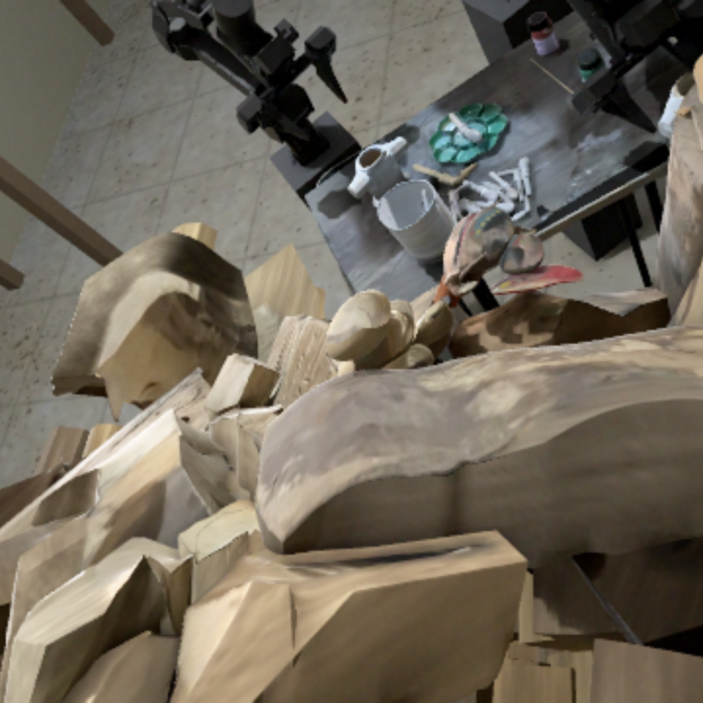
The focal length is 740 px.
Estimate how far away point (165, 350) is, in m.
1.28
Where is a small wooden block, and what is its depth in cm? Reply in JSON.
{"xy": [248, 373], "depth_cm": 106.8}
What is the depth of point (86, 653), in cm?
66.0
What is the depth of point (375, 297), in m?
0.72
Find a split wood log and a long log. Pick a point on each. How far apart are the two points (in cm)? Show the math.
Split wood log: at (196, 317), depth ~ 132.2 cm
Long log: at (325, 467), depth ~ 65.2 cm
Offset in the image plane ~ 33.0 cm
Depth offset = 132.2 - 65.2 = 67.0 cm
Straight-line distance = sqrt(offset in the image plane**2 + depth offset**2) = sqrt(33.0**2 + 67.0**2) = 74.7 cm
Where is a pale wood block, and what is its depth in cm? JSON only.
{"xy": [135, 592], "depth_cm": 69.1}
